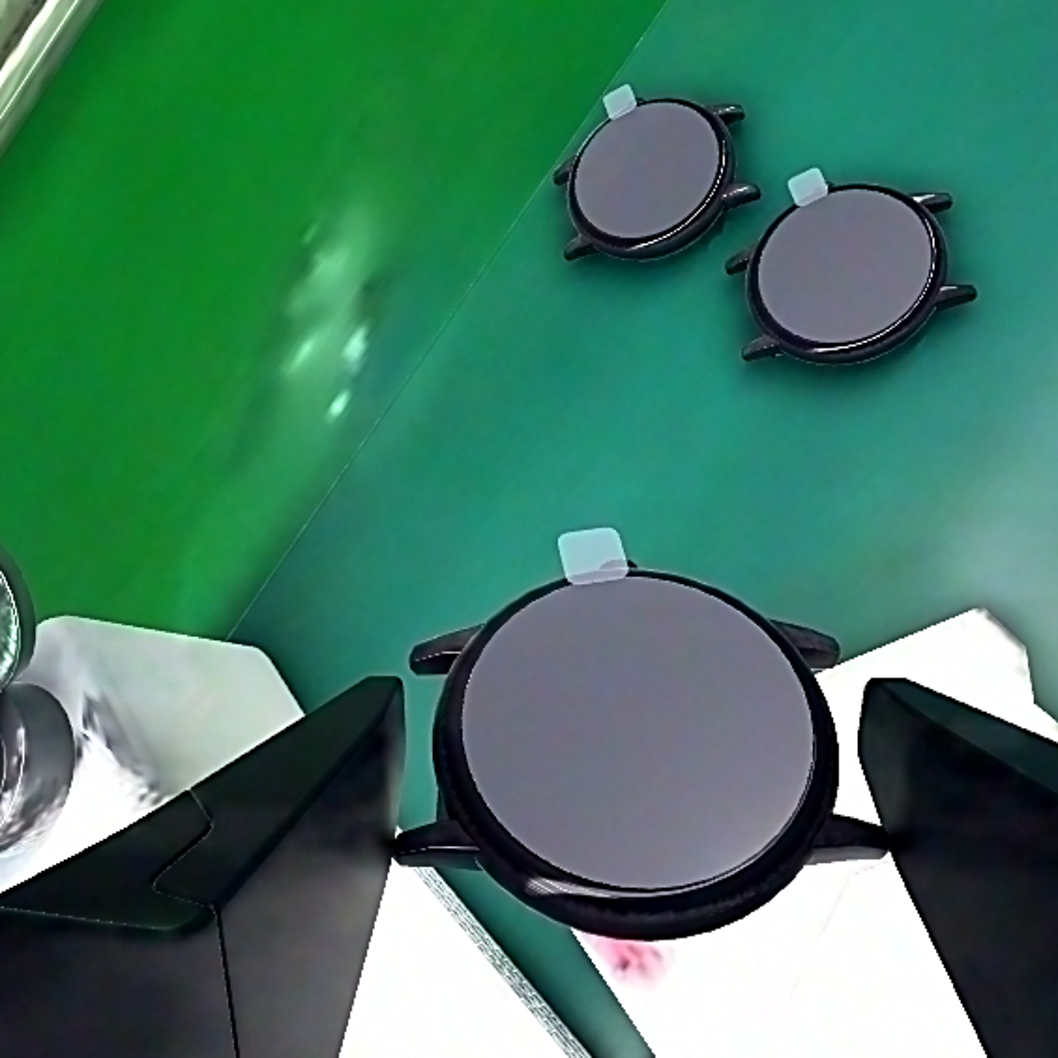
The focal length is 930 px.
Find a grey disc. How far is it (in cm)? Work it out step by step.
Position in the image: (594, 748)
Opposite edges: (493, 636), (782, 829)
Span in pixels = √((782 − 493)² + (829 − 636)²) = 348 px
Actual span ≈ 3.8 cm
Depth = focal length × actual span ÷ span in pixels = 930 × 3.8 ÷ 348 = 10.2 cm
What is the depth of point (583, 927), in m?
0.09
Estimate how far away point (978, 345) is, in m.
0.22
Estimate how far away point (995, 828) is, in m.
0.08
